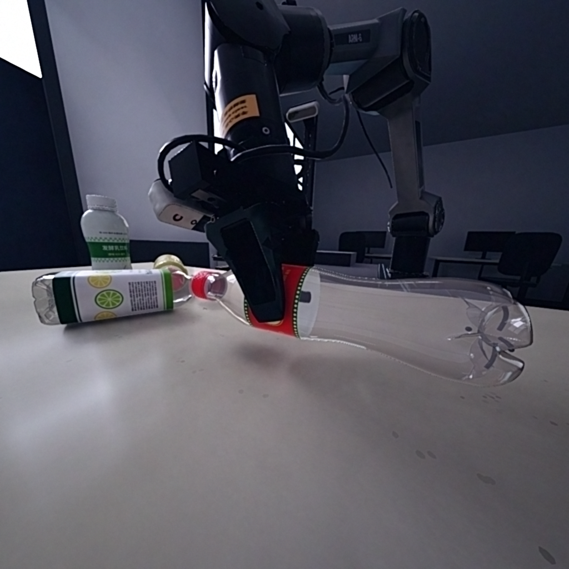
I need the actual distance from the clear soda bottle located at (480, 331) to the juice bottle located at (164, 291), not the on-screen one. Answer: 30.9 centimeters
Could you estimate how far the juice bottle located at (164, 291) is from the camera? Answer: 25.5 centimeters
what is distance of the clear soda bottle located at (480, 331) to the camera Answer: 8.3 centimeters
Camera-to-pixel (261, 181) range? Answer: 11.1 centimeters
Could you tell me how far apart pixel (392, 427) and pixel (161, 165) really are? Answer: 21.3 centimeters
From the camera, how far is pixel (186, 354)? Answer: 16.6 centimeters
